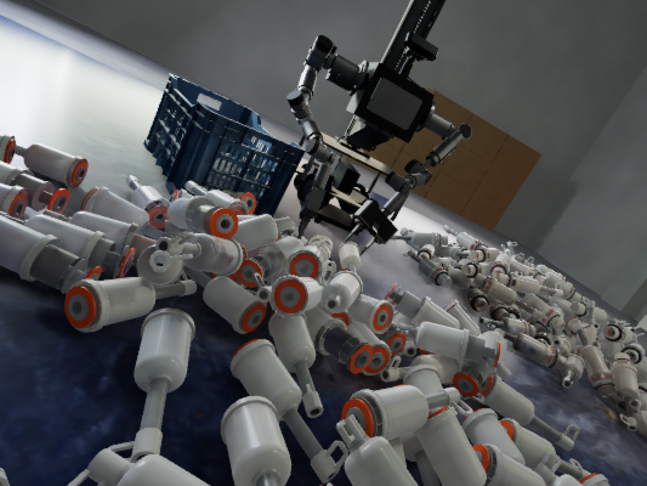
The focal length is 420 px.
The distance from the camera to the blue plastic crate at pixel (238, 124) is 1.33 meters.
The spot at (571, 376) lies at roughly 1.48 meters from the camera.
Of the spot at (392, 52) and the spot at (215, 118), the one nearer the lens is the spot at (215, 118).
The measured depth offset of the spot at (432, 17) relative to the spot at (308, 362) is 1.11 meters.
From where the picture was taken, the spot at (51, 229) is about 0.76 meters away.
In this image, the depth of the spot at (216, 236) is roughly 0.85 meters.
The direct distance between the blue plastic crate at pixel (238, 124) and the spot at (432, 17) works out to 1.18 meters.
